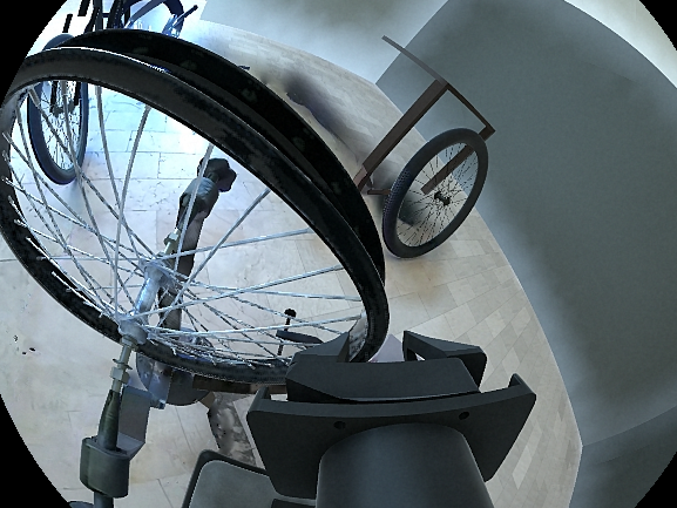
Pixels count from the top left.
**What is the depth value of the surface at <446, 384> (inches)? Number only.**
3.1

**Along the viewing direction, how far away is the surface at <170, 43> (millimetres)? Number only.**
66

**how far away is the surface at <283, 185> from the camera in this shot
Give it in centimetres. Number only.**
8.2

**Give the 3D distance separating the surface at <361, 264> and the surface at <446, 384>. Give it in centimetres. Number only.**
6.0

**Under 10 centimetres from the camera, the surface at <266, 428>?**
yes

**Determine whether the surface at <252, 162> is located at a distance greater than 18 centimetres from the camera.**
no

